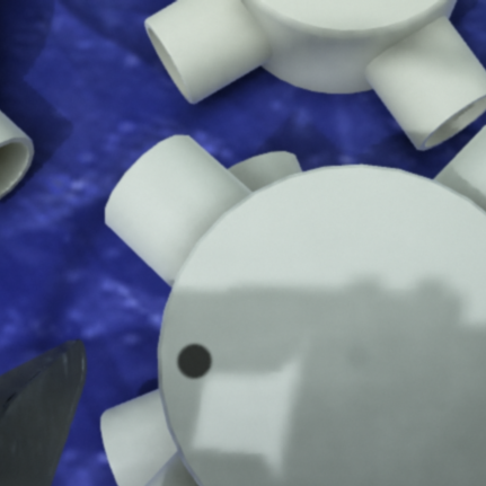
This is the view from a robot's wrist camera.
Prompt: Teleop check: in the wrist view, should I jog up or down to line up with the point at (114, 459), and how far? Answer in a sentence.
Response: To line the gripper up with the point at (114, 459) in its own frame, it must move 1.5 inches down.

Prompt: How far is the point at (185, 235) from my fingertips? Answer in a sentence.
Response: The gap between the jaw tips and the point at (185, 235) is about 1.3 inches.

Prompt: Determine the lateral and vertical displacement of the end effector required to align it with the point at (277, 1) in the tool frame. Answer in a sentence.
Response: To line the gripper up with the point at (277, 1) in its own frame, it should move 0.4 inches left and 2.3 inches up.

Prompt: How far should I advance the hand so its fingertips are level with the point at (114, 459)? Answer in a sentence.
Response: Ignoring sideways offset, the point at (114, 459) is ahead of the fingertips along the tool axis by 0.6 inches.

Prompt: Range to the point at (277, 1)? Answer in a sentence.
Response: The z-distance from the camera to the point at (277, 1) is 6.8 inches.

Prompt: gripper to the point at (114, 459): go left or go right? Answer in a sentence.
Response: Compared with the jaws, the point at (114, 459) is off to the left.

